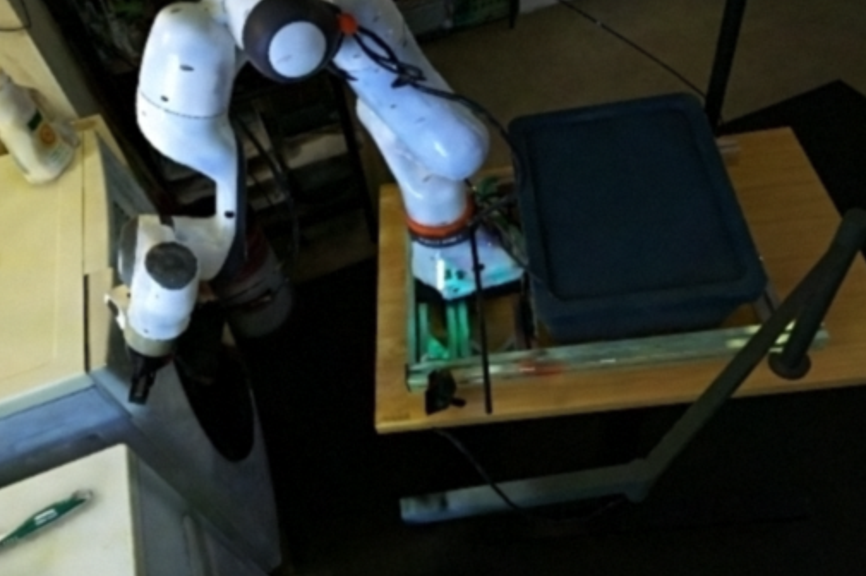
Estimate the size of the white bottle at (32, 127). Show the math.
True size ≈ 19.9 cm
Opposite edges: (4, 85), (63, 174)
Size in pixels = sqrt((63 - 4)^2 + (174 - 85)^2) = 107 px
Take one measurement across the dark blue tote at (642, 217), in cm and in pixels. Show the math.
True size ≈ 36.9 cm
Opposite edges: (523, 235), (738, 203)
Size in pixels = sqrt((738 - 523)^2 + (235 - 203)^2) = 217 px
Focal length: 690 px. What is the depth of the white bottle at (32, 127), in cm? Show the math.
Depth = focal length * true size / size in pixels = 690 * 19.9 / 107 = 128.3 cm
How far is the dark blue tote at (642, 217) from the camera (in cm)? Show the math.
Depth = focal length * true size / size in pixels = 690 * 36.9 / 217 = 117.3 cm
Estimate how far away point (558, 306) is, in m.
1.135
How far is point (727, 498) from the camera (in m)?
1.702
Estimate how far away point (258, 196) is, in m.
2.258
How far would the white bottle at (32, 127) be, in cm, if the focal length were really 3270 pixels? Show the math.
Depth = focal length * true size / size in pixels = 3270 * 19.9 / 107 = 608.2 cm
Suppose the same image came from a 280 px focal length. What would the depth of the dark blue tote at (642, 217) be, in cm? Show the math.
Depth = focal length * true size / size in pixels = 280 * 36.9 / 217 = 47.6 cm
